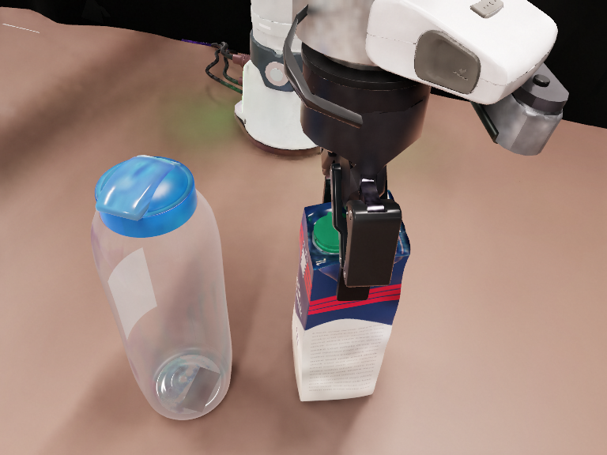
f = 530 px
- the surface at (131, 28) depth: 41.3 inches
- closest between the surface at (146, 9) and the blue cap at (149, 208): The blue cap at (149, 208)
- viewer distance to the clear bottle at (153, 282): 13.3 inches
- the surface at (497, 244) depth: 26.0 inches
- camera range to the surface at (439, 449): 18.6 inches
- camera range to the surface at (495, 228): 26.8 inches
